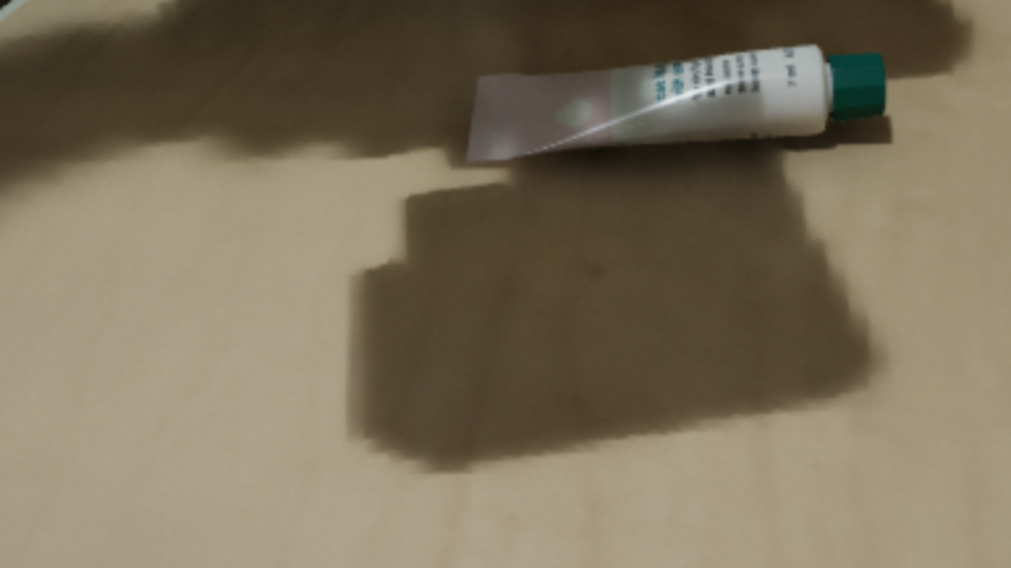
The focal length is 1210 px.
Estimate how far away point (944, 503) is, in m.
0.139
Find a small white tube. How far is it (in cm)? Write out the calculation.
Position in the image: (698, 95)
Edges: (471, 119), (832, 88)
Apparent span = √((832 - 471)² + (119 - 88)²) = 362 px
True span ≈ 6.1 cm
Distance from the camera = focal length × true span / apparent span = 1210 × 6.1 / 362 = 20.4 cm
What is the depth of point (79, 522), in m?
0.144
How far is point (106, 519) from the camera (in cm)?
14.4
